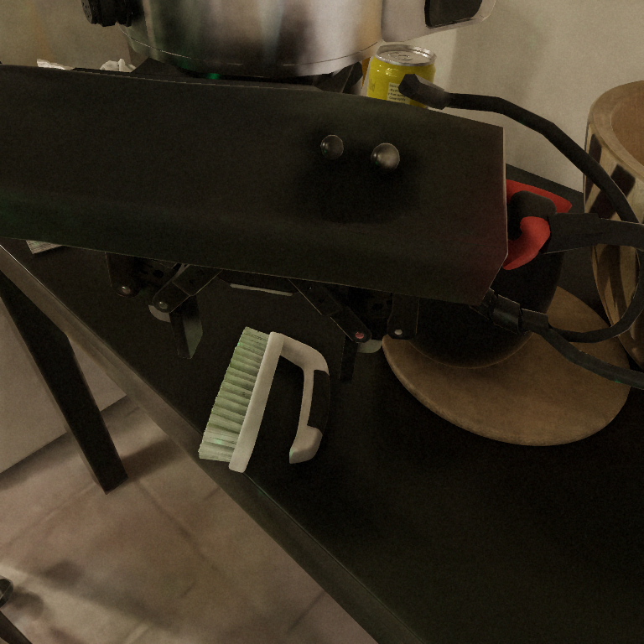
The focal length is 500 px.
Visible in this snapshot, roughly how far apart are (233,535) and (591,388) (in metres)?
0.847

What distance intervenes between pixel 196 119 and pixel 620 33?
20.93 inches

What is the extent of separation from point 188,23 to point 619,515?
1.055 feet

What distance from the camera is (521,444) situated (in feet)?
1.038

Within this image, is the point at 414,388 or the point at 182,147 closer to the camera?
the point at 182,147

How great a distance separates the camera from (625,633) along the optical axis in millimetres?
243

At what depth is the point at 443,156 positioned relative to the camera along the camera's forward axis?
10.7 cm

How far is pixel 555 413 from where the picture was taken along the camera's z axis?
326 millimetres

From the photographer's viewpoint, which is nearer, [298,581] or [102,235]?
[102,235]

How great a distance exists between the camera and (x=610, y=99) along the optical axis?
353 millimetres

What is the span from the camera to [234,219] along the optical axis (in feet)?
0.332

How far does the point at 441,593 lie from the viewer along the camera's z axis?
0.252 meters

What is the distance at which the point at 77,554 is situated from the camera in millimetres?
962

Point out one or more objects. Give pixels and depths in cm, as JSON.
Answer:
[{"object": "green white brush", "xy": [233, 397], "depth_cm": 28.9}]

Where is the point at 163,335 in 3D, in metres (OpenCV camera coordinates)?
(-0.119, 0.010, 0.373)

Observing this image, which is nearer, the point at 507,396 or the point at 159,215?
the point at 159,215

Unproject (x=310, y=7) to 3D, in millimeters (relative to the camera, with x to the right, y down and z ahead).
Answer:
(-3, -81, 128)

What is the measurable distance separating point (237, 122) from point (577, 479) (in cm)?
29.4
